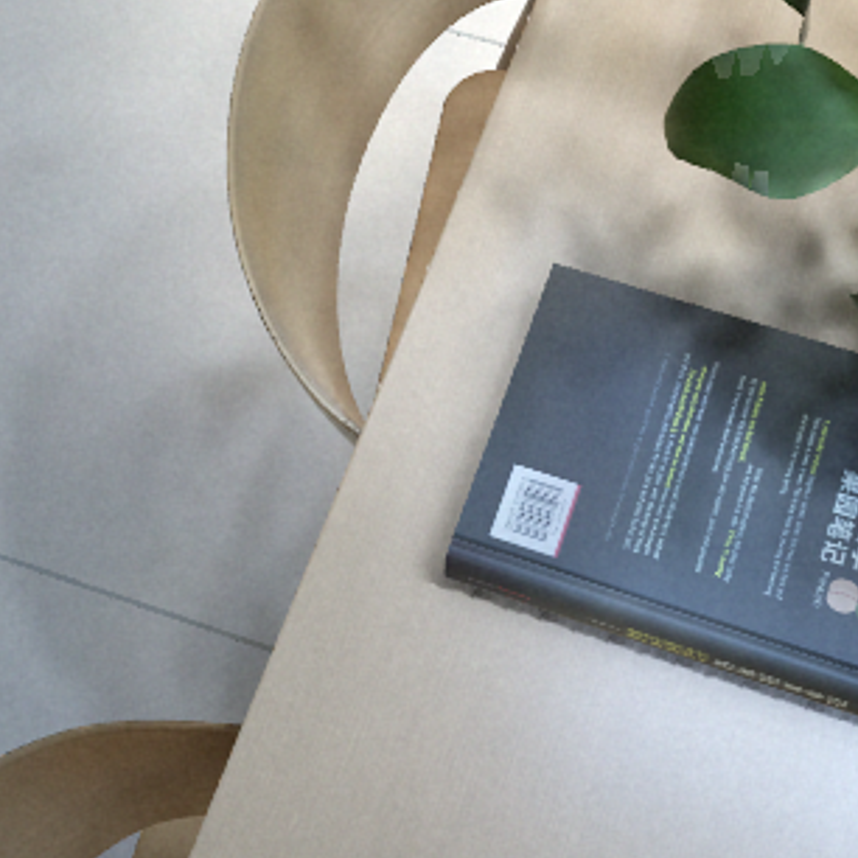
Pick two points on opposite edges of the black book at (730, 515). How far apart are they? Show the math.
Real size: about 17.7 cm
Edges: (684, 655), (791, 333)
Apparent size = sqrt((791 - 684)^2 + (655 - 333)^2) = 339 px
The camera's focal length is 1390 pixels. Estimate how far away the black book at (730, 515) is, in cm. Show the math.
Depth = focal length * real size / apparent size = 1390 * 17.7 / 339 = 72.6 cm
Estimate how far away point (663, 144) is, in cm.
79.8
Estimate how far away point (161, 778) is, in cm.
77.2
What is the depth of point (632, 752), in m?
0.673
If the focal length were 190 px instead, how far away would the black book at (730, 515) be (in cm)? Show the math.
Depth = focal length * real size / apparent size = 190 * 17.7 / 339 = 9.9 cm
